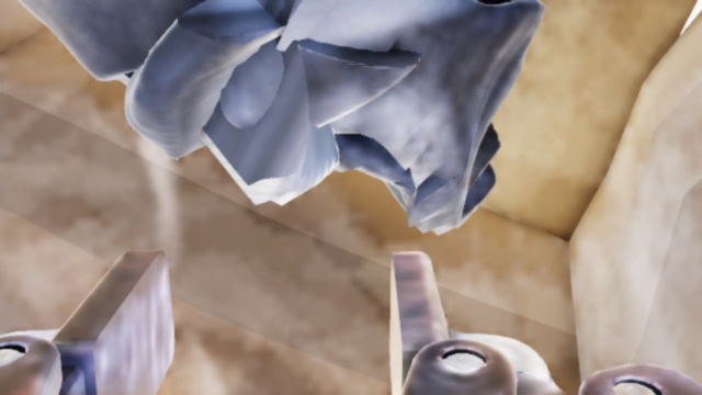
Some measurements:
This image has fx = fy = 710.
The spot at pixel [371, 105] right of the gripper?
Answer: Yes.
How far off is the spot at pixel [431, 171] from the fingertips in each gripper direction?
Answer: 3.6cm to the right / 0.2cm up / 8.1cm forward.
Does the spot at pixel [622, 149] appear on the left or right relative to the tool tip?
Answer: Right.
How far above or below the gripper's pointing line is the spot at pixel [371, 105] in the wrist camera image?
Answer: 2.4cm up.
Give the depth of the spot at pixel [371, 105] relative to the camera.
Answer: 18.2cm.
By how much should the gripper move forward to bring its tips level with the spot at pixel [622, 149]?
Answer: 21.6cm.
